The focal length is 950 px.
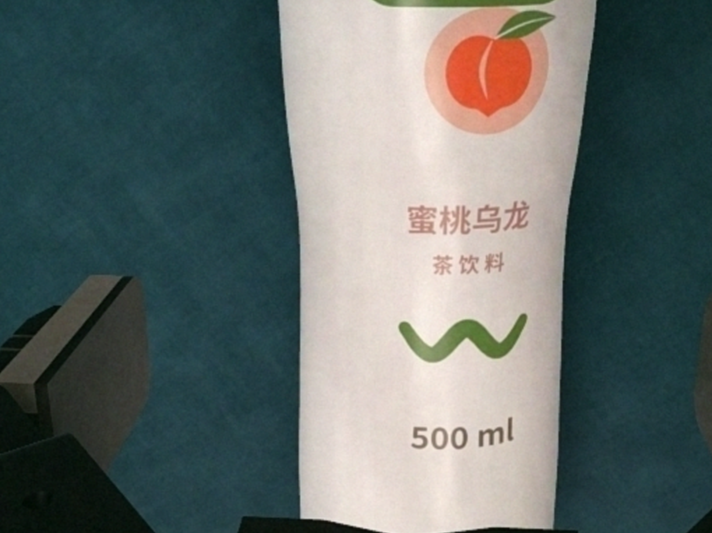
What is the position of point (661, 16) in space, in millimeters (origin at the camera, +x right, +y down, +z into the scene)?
(72, -59, 221)

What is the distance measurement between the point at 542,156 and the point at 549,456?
0.07 m

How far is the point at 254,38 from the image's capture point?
0.23 meters

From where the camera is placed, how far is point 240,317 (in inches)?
10.30

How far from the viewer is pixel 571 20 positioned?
172mm

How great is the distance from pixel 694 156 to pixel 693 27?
32 mm

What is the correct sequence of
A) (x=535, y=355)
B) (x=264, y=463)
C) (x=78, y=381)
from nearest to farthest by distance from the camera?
(x=78, y=381)
(x=535, y=355)
(x=264, y=463)

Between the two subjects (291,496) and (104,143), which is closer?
(104,143)

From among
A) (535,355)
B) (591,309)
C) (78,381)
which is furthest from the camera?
(591,309)

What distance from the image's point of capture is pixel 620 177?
0.24m

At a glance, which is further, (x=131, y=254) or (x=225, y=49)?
(x=131, y=254)

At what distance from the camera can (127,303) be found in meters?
0.14

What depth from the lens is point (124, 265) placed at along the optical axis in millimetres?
259

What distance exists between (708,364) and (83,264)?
0.17 m

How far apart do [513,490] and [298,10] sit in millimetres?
110

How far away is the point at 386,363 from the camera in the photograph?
19.4cm

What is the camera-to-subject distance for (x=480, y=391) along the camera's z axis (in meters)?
0.20

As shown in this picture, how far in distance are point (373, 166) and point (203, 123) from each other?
0.08 metres

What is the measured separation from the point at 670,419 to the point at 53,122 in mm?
183

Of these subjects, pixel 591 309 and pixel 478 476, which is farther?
pixel 591 309

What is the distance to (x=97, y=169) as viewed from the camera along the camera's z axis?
0.25 meters

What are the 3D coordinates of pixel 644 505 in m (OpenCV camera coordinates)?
(0.083, 0.069, 0.273)

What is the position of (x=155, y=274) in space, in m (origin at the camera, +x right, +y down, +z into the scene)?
(-0.054, 0.002, 0.259)
